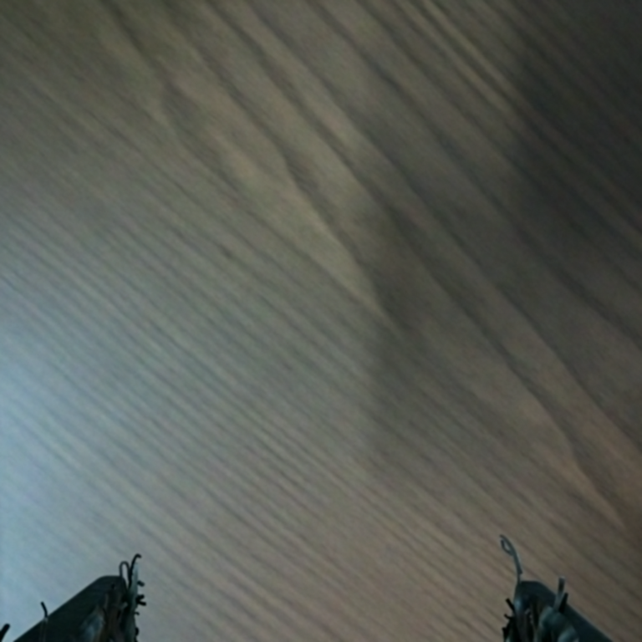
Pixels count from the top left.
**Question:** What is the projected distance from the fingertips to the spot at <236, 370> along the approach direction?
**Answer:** 129 mm

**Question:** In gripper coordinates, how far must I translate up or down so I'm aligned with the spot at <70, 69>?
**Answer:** Up by 62 mm

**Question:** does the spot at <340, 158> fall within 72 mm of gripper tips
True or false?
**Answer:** False

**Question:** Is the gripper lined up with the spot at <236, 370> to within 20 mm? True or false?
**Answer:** False

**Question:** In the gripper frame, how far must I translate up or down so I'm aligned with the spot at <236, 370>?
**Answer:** Down by 28 mm

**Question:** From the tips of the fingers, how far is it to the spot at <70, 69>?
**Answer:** 187 mm

